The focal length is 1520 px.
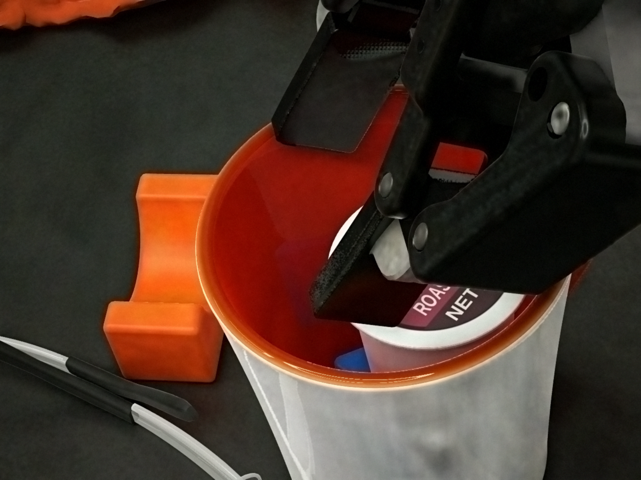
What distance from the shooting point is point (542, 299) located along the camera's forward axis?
1.107ft

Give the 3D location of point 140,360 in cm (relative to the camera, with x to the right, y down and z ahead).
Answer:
(-5.4, 3.6, 46.1)

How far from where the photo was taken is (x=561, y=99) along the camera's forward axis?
0.812 ft

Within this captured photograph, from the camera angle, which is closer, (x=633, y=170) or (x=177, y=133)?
(x=633, y=170)

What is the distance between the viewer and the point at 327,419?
35.0cm

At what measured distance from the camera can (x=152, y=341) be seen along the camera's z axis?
1.480 feet

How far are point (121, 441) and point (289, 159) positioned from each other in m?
0.12

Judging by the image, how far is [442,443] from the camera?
1.174ft

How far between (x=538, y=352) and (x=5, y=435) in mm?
189

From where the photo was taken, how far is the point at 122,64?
557 millimetres

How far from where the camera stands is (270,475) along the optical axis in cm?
44.6

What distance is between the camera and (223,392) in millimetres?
465

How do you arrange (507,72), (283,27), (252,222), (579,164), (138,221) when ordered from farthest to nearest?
(283,27) → (138,221) → (252,222) → (507,72) → (579,164)

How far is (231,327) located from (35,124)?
22.4 cm

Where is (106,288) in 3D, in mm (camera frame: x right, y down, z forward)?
(-70, 16, 495)

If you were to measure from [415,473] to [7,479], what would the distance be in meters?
0.15

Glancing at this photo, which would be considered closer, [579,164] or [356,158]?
[579,164]
